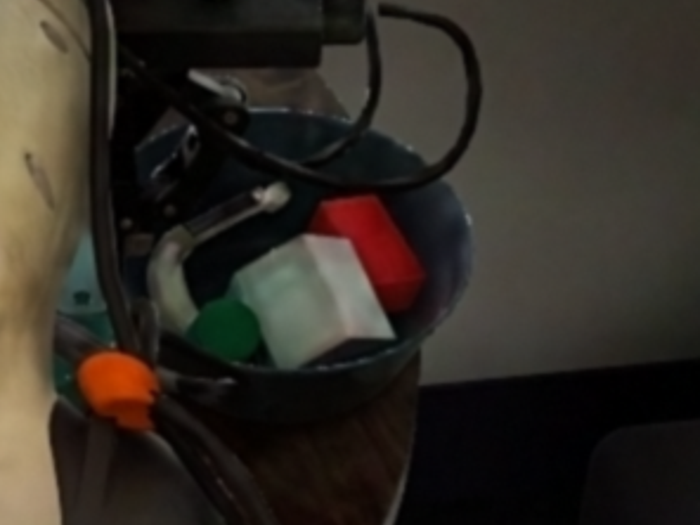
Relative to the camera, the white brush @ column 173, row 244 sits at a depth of 1.48 m.
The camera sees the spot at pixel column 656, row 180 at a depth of 2.67 m.
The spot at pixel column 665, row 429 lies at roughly 2.46 m from the camera.
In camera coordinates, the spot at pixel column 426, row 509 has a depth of 2.88 m.
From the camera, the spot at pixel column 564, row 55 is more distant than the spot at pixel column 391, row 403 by 1.06 m.
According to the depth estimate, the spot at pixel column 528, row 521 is 2.88 m from the camera.
